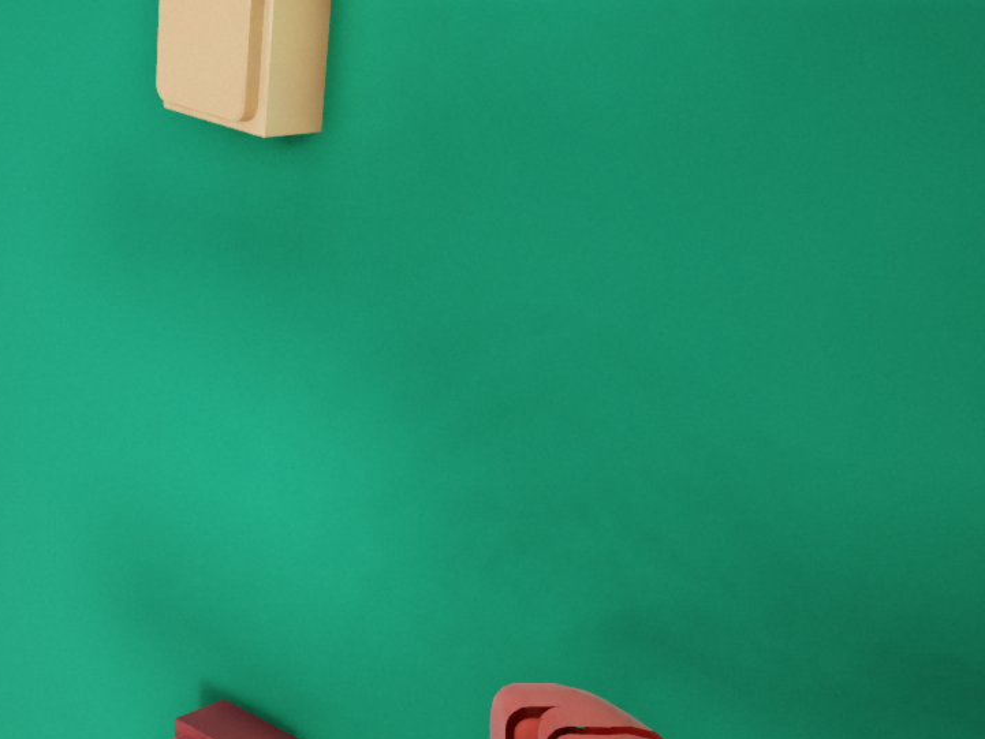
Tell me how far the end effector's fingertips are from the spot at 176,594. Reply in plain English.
Straight-line range from the fingertips to the spot at 176,594: 8.8 cm.
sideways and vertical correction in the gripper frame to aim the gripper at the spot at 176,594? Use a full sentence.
To line the gripper up with the spot at 176,594 in its own frame, it should move 1.4 cm left and 2.8 cm down.
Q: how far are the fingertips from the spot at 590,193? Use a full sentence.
The spot at 590,193 is located 5.7 cm from the end effector's fingertips.
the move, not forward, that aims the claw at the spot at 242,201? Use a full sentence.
To aim the arm at the spot at 242,201, jog it 0.4 cm left and 2.1 cm up.
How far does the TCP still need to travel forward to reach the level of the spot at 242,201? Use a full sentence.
The along-axis distance from the fingertips to the spot at 242,201 works out to 7.4 cm.
